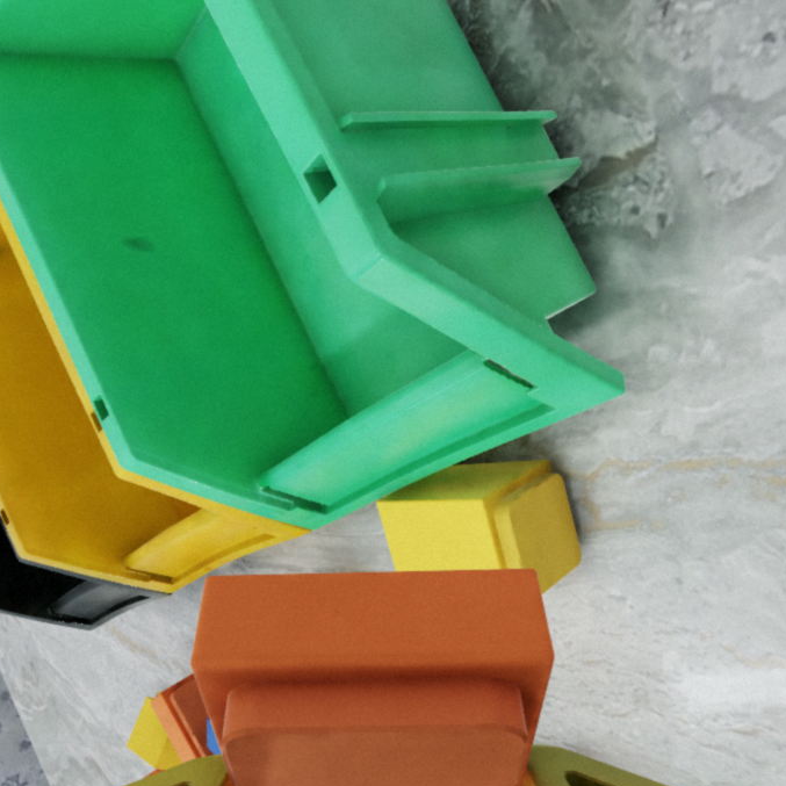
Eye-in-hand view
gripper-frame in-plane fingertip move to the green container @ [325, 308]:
0.7 inches left; 0.6 inches up.
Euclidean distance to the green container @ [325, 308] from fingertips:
7.1 inches.
